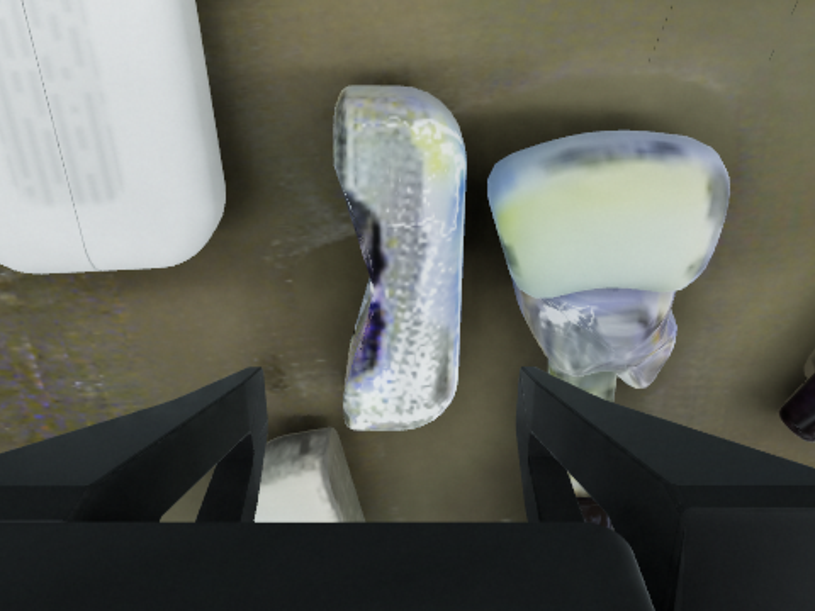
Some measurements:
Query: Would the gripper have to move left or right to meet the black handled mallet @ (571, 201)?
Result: right
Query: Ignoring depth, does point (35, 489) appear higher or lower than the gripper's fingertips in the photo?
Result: lower
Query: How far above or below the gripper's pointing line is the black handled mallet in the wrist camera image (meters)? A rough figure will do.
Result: 0.03 up
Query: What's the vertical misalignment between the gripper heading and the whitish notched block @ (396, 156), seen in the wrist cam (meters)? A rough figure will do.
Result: 0.04 up
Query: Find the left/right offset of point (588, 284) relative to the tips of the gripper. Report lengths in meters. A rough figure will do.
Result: 0.05 to the right
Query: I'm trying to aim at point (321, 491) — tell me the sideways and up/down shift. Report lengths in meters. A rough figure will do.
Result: 0.02 to the left; 0.06 down
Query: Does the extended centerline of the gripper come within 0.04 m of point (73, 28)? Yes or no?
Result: no
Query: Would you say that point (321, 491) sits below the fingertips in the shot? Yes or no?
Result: yes
